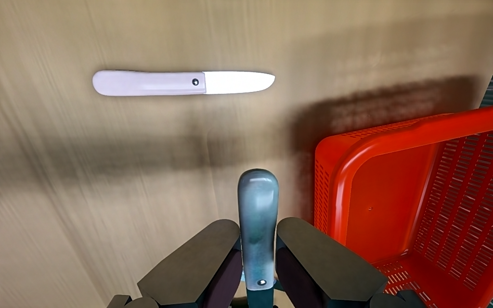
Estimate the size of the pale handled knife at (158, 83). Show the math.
Actual size ~ 16.8 cm
Opposite edges: (92, 83), (272, 83)
Size in pixels = 272 - 92 = 180 px
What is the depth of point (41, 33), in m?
0.162
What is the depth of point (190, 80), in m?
0.188
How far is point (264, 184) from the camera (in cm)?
9.6
